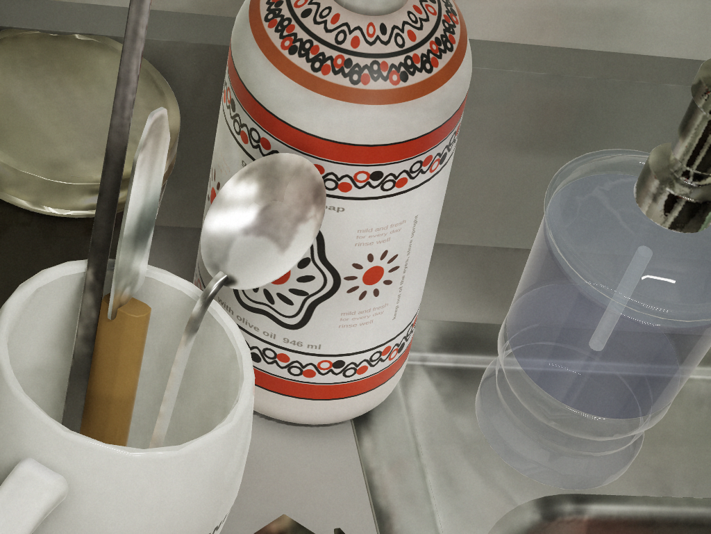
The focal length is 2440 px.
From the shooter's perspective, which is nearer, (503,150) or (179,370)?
(179,370)

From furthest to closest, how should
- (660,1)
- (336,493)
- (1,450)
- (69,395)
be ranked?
(660,1) → (336,493) → (69,395) → (1,450)

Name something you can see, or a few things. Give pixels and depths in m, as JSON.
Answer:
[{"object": "clear soap dispenser", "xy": [614, 258], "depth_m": 0.886}, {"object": "long metal utensil", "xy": [101, 245], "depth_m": 0.821}, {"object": "soup spoon", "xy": [273, 222], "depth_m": 0.833}]

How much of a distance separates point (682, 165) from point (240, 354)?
0.181 meters

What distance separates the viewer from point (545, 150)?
1027 millimetres

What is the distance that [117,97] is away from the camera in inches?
31.71

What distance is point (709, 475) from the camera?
39.40 inches

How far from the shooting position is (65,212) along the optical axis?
2.904 feet

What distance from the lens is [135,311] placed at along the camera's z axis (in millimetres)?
823

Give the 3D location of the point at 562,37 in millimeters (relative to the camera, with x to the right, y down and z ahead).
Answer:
(86, -94, 1006)

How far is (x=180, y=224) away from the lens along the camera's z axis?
3.343 ft

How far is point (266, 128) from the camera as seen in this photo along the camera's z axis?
2.783 feet

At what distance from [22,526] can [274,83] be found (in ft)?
0.588

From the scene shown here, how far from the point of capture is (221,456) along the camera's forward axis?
794 mm

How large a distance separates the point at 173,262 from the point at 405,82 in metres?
0.204

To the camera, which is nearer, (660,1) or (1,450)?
(1,450)

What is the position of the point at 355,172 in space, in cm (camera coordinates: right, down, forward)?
(0.0, -3.3, 84.8)

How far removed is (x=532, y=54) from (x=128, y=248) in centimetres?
25.5
